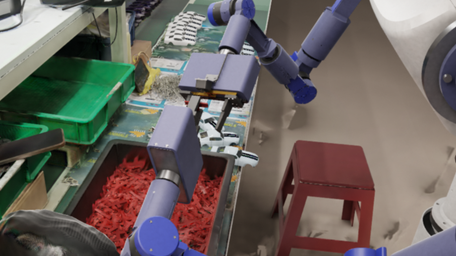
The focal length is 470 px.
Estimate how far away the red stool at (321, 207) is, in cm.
186.7
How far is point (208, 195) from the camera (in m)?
1.115
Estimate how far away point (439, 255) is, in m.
0.579
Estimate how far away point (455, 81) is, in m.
0.618
